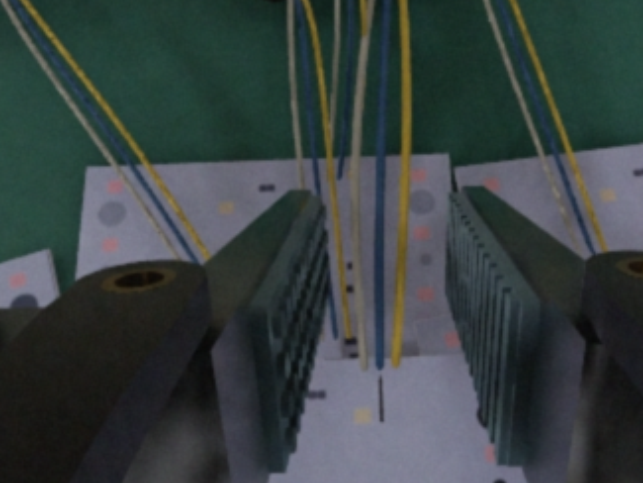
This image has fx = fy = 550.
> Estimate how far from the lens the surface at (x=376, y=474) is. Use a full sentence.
The z-distance from the camera to the surface at (x=376, y=474) is 0.111 meters.
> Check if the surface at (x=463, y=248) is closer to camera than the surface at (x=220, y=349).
No
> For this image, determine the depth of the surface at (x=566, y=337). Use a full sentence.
From the lens, the surface at (x=566, y=337) is about 0.047 meters away.
